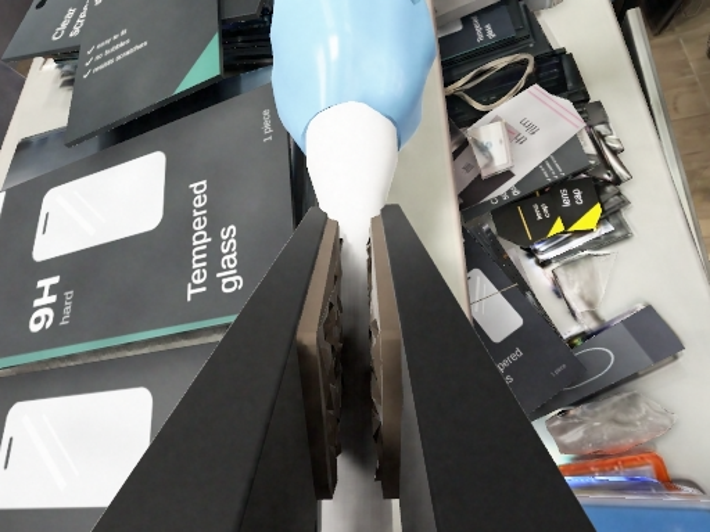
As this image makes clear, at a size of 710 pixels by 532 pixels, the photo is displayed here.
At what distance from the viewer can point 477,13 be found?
0.525 meters

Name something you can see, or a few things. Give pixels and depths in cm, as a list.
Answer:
- small white box [495,154]: 43.2 cm

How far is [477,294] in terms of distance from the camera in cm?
40.1

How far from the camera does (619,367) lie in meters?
0.358

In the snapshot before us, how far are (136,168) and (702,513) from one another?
18.22 inches

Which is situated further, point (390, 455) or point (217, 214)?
point (217, 214)

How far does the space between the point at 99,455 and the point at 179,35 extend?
0.184m

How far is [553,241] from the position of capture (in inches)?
16.58

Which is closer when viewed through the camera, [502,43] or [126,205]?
[126,205]

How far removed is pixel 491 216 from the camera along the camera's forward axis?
44.7cm

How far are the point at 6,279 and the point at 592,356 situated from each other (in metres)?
0.452

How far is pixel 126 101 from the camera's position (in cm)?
17.0

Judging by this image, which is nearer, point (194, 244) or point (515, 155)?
point (194, 244)

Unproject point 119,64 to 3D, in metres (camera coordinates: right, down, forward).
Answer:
(-0.116, -0.099, 0.182)

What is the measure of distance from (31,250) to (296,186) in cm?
14.0

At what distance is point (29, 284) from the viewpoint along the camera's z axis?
6.72 inches

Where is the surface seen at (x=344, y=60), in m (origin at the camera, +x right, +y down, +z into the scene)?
(-0.002, -0.040, 0.072)

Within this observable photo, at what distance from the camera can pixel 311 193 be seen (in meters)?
0.145
